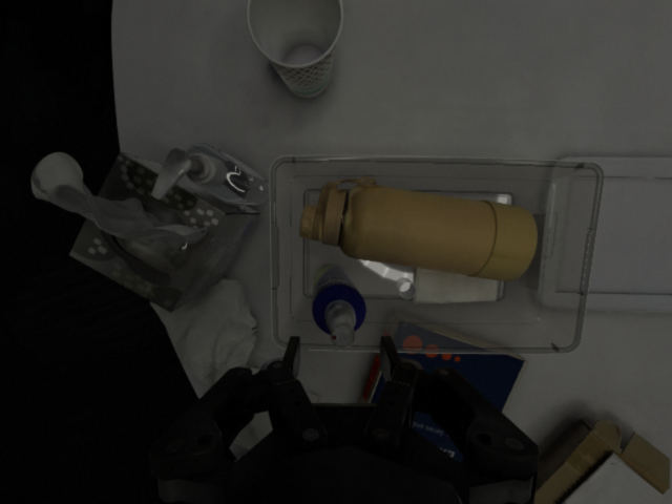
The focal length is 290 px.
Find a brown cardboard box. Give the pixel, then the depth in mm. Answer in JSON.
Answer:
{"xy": [582, 456], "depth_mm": 391}

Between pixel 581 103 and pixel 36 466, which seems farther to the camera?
pixel 36 466

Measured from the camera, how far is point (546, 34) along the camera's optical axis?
0.368 meters

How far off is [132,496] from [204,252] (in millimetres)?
1678

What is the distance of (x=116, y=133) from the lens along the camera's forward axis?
107.5 cm

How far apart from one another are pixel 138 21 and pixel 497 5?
1.478ft

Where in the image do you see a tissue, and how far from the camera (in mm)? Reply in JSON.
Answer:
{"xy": [61, 190], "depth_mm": 215}

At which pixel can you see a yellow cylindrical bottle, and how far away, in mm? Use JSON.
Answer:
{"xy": [479, 253], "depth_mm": 316}

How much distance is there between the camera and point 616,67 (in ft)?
1.226

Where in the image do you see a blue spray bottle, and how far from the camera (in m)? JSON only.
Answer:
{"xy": [339, 288], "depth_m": 0.271}

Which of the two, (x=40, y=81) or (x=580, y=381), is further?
(x=40, y=81)

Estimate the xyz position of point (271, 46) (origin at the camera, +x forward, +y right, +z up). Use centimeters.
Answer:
(32.2, -7.1, 22.7)

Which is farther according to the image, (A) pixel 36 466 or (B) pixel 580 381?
(A) pixel 36 466

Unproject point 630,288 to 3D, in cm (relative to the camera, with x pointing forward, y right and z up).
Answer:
(40.7, 41.1, -5.0)

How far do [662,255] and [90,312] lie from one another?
5.404 feet

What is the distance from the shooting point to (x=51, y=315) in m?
1.177

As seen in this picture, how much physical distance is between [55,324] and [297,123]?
56.19 inches

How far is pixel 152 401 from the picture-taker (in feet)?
4.036

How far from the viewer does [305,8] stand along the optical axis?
1.006 ft

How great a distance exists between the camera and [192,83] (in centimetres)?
37.8

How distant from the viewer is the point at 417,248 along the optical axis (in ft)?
1.040
